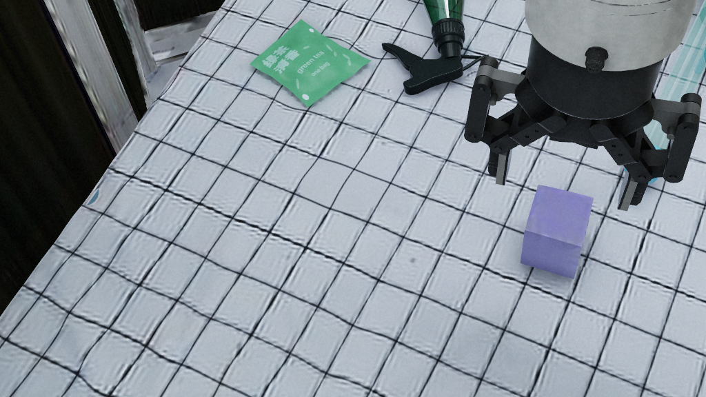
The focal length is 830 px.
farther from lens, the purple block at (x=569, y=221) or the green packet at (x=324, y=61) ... The green packet
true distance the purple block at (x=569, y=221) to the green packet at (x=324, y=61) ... 32.6 cm
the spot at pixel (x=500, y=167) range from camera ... 58.1 cm
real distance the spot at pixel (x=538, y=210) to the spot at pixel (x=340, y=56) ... 30.0 cm
